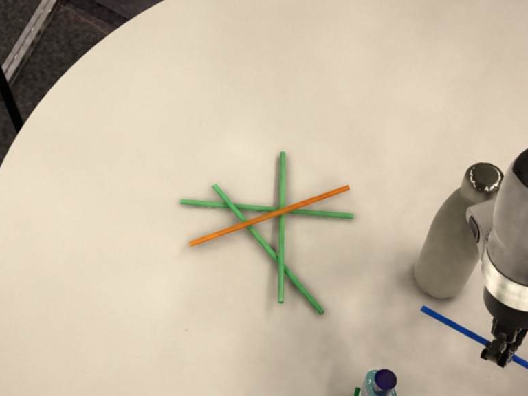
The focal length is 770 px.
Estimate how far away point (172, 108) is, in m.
1.249
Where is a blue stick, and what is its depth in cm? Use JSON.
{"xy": [442, 319], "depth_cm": 95.5}
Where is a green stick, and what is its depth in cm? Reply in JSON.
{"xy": [280, 271], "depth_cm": 106.0}
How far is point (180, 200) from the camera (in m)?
1.145
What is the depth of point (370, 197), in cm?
113.9
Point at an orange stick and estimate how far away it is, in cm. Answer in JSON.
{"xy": [207, 238], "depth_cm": 109.6}
